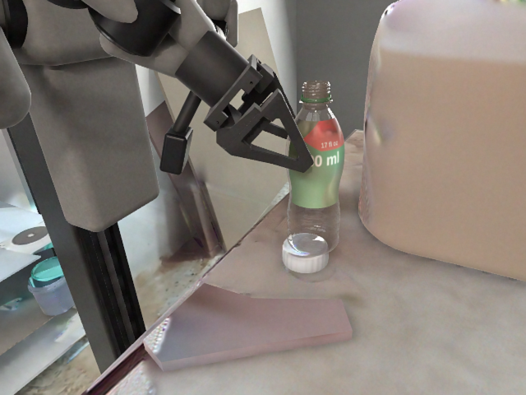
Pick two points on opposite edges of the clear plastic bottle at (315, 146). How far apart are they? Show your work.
Actual size: about 18.7 cm
Endpoints: (308, 254), (321, 80)
Size in the image = sqrt((321 - 308)^2 + (254 - 80)^2) = 174 px
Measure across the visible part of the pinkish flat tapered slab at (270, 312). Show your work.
Actual size: about 18.9 cm
Endpoints: (149, 333), (341, 300)
Size in the image = sqrt((341 - 149)^2 + (333 - 300)^2) = 195 px
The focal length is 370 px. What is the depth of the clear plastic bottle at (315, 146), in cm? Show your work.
Depth = focal length * actual size / size in the image = 370 * 18.7 / 174 = 39.8 cm
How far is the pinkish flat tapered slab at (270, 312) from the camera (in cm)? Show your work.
Depth = focal length * actual size / size in the image = 370 * 18.9 / 195 = 35.9 cm
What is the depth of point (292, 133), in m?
0.32
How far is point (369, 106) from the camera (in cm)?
43.2
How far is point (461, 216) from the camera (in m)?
0.39
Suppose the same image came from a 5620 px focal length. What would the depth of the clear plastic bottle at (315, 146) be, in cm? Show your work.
Depth = focal length * actual size / size in the image = 5620 * 18.7 / 174 = 604.0 cm
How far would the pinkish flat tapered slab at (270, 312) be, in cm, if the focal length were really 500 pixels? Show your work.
Depth = focal length * actual size / size in the image = 500 * 18.9 / 195 = 48.5 cm
